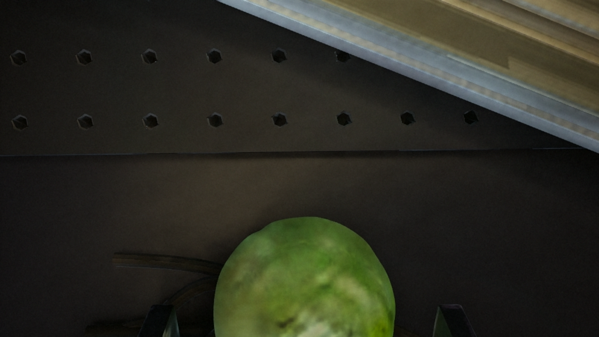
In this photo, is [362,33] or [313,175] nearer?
[362,33]

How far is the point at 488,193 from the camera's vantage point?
18.6 cm

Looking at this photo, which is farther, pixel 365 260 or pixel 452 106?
pixel 452 106

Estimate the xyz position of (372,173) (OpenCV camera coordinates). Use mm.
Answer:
(31, 2, 185)

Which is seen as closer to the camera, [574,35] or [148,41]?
[574,35]

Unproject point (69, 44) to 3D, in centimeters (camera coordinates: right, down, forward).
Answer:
(-9.0, -4.9, 16.9)

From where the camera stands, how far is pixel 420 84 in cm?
17.2

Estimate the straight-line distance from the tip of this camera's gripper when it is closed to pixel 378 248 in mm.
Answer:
45

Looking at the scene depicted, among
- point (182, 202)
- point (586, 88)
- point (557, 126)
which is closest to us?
point (586, 88)

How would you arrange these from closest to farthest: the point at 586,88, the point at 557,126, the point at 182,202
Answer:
the point at 586,88, the point at 557,126, the point at 182,202

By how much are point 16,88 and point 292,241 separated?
12.6 cm

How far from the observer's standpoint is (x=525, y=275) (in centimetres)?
18.7

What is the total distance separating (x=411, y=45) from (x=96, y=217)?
14.3cm

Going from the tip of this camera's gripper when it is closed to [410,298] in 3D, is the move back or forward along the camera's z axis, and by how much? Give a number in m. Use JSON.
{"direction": "forward", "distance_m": 0.031}

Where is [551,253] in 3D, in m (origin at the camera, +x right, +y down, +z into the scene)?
(0.109, 0.037, 0.187)

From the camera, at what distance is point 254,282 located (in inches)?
5.10

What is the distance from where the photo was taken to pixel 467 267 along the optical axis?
7.33 inches

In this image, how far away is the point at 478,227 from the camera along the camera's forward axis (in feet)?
0.610

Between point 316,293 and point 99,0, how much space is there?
0.139 metres

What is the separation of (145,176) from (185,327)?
0.213 feet

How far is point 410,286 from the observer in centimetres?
18.6

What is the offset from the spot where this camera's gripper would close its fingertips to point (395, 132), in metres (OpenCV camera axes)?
(0.036, -0.061, 0.017)

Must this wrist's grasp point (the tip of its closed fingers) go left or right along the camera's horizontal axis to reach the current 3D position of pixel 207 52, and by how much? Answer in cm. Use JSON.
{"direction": "left", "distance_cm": 3.9}

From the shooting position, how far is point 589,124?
0.144 meters

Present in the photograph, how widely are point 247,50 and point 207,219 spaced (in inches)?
2.83

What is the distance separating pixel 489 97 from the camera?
0.517 feet

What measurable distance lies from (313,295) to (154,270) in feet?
0.291
